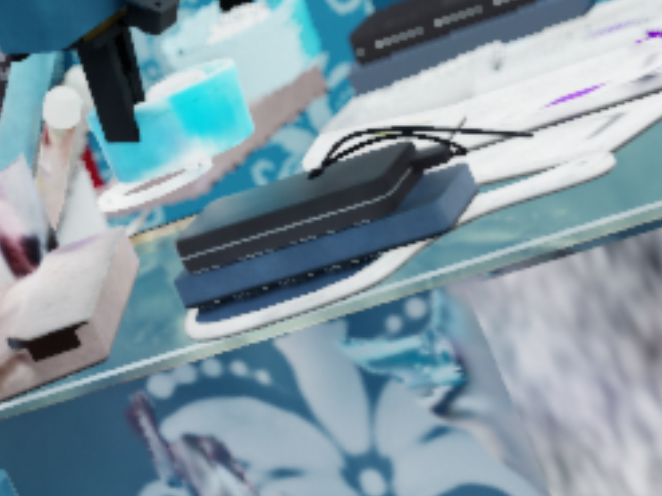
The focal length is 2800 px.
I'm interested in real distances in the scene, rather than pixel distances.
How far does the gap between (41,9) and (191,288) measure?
7.05 inches

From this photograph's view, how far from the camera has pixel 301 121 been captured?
177.0cm

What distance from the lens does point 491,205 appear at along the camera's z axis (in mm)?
1553

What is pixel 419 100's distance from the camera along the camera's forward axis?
174.3 cm

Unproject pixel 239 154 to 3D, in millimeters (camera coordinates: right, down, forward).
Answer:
(-58, -60, 1790)

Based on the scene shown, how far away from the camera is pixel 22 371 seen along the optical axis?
159.8cm

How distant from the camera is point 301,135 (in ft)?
5.819

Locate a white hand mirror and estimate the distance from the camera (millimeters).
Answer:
(215, 325), 1546 millimeters

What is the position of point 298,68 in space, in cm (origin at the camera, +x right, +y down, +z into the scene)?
(-2.0, -11.3, 175.7)

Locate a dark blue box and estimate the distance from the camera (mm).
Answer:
[432, 207], 1520 mm

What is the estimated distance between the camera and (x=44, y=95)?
5.892 ft

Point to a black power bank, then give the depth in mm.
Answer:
(373, 183), 1526 mm

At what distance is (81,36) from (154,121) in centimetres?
8.9

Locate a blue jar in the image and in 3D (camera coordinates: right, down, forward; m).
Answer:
[205,95], at (-0.075, -0.091, 1.668)

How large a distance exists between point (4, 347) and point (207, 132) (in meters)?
0.178

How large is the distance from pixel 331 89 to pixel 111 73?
16.9 cm

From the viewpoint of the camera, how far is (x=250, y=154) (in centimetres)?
178.8

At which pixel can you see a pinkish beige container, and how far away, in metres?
(57, 336), 1.591 metres

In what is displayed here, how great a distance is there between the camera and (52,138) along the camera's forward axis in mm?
1792
